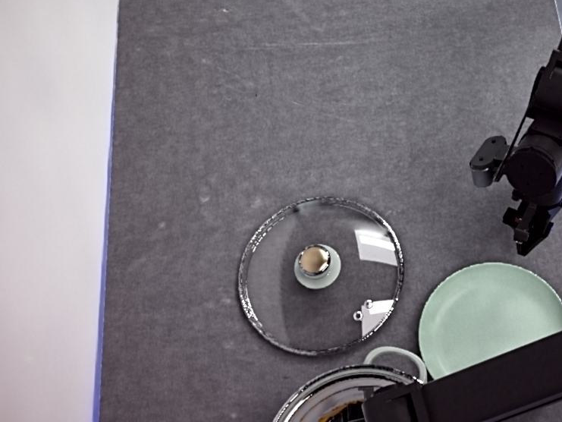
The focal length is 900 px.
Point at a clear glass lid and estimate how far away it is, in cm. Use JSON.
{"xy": [313, 281], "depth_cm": 123.3}
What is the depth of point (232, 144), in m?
1.39
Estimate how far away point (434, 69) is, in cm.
141.0
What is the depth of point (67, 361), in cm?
119.4
